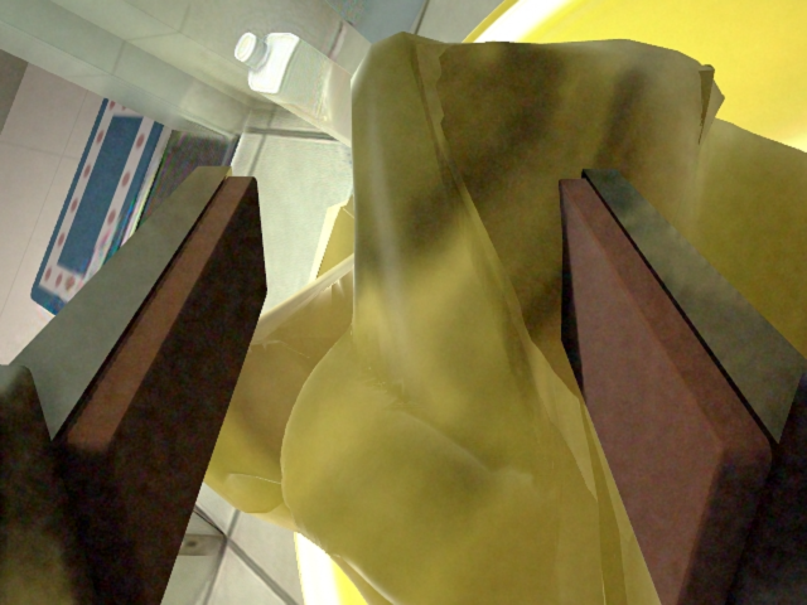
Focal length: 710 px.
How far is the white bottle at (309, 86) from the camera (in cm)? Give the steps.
Physical span ≈ 8.2 cm
Opposite edges: (294, 113), (327, 57)
Apparent span = √((327 − 294)² + (113 − 57)²) = 65 px
Depth = focal length × physical span ÷ apparent span = 710 × 8.2 ÷ 65 = 89.6 cm
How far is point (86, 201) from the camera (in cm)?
169.5
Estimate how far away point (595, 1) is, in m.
0.235
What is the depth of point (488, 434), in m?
0.060
